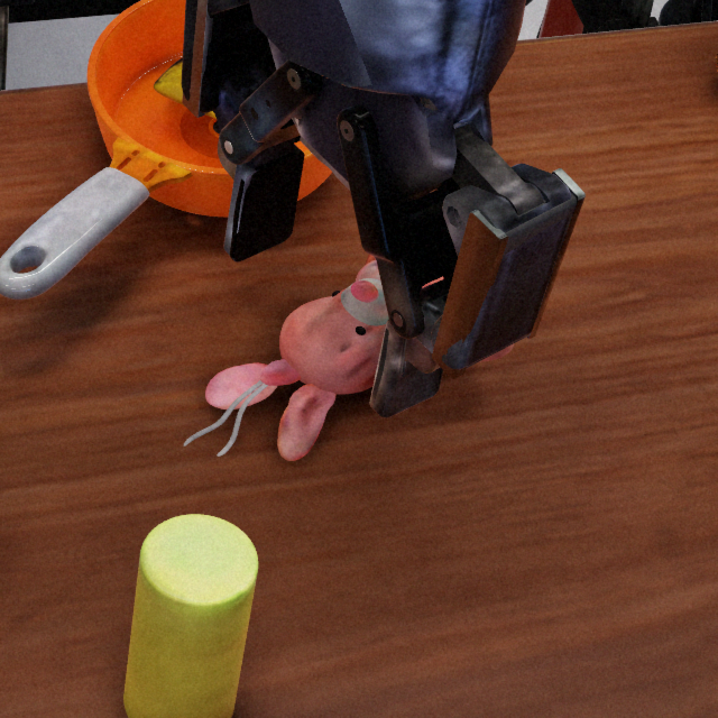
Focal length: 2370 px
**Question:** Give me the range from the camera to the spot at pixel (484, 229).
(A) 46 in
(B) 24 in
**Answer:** B

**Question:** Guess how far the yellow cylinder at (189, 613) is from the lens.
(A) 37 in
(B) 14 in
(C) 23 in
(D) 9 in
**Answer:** C

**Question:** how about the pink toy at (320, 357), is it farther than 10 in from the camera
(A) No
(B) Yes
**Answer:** B

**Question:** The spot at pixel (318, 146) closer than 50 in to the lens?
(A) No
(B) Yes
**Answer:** B

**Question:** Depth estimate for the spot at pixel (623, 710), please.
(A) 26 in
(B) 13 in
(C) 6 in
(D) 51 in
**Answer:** A

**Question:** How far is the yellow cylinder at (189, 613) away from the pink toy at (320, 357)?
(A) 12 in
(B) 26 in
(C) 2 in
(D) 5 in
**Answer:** D

